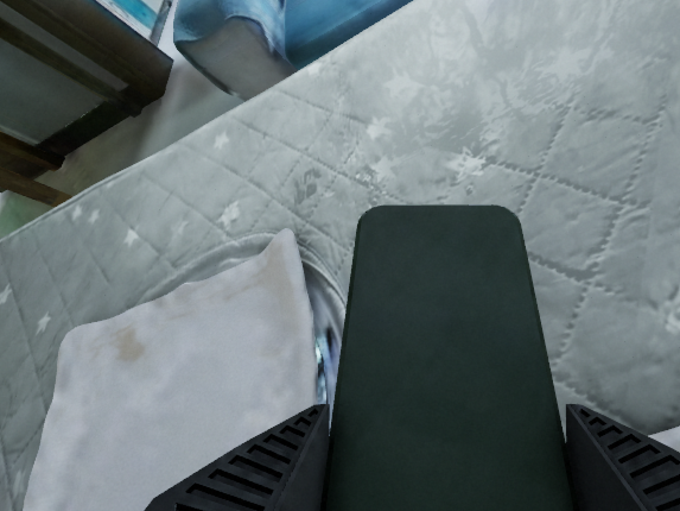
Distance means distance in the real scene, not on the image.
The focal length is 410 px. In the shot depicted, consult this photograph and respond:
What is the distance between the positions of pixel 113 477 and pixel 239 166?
0.260m

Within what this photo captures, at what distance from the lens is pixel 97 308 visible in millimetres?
486

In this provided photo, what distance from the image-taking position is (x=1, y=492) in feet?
1.494

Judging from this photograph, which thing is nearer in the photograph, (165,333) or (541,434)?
(541,434)

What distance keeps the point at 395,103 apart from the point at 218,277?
8.24 inches

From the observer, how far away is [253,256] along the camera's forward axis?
37.1cm

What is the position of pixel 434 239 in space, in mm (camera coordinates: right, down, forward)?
(39, -8, 156)

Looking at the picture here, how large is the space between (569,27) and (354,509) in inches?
12.25

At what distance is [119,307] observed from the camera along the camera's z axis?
0.463 metres

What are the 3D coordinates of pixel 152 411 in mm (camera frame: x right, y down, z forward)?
(-130, 107, 365)

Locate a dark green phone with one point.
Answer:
[425, 420]

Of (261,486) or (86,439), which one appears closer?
(261,486)

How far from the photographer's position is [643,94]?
20.4cm

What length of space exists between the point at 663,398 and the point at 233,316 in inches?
11.41

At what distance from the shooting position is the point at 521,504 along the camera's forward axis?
110 mm

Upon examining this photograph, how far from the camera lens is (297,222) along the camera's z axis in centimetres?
35.3

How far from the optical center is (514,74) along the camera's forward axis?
266 millimetres

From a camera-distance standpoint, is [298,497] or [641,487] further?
[298,497]
